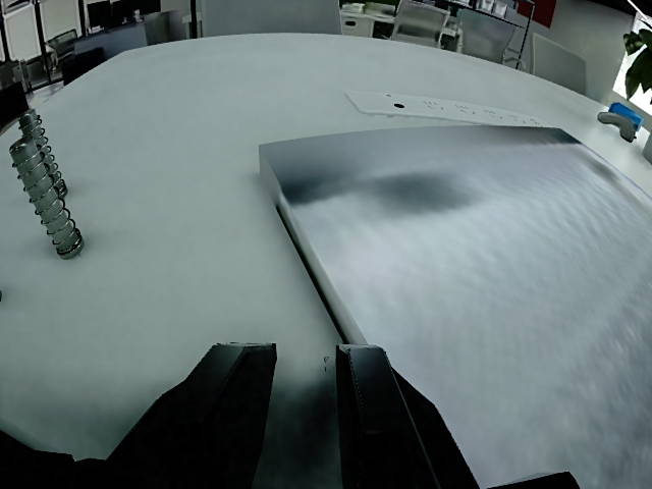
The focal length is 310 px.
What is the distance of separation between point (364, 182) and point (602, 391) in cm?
12.8

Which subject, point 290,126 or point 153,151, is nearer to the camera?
point 153,151

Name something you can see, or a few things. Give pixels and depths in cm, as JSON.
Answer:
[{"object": "controller", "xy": [628, 133], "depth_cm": 44.6}, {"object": "green potted plant", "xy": [634, 82], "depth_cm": 37.7}, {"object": "white socket strip", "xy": [488, 113], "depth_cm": 29.7}]

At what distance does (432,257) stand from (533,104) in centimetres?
51.6

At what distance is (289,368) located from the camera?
92 mm

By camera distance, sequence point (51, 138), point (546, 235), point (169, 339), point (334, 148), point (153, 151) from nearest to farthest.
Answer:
1. point (169, 339)
2. point (546, 235)
3. point (334, 148)
4. point (153, 151)
5. point (51, 138)

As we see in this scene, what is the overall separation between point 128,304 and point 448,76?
0.529 m

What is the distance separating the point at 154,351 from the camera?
0.089 metres

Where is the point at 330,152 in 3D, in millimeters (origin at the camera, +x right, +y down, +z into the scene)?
(2, -46, 151)

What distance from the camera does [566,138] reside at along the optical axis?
258 millimetres

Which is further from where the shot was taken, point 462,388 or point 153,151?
point 153,151

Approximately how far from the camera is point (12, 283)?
96mm

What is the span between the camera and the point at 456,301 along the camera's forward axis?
0.303 feet

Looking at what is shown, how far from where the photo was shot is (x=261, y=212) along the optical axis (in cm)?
14.4

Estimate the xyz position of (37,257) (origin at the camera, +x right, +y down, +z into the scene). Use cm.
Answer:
(-14.8, 0.7, 11.0)

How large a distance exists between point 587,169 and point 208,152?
0.306m

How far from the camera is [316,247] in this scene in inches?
4.11

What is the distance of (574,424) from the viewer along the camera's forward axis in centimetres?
6.1
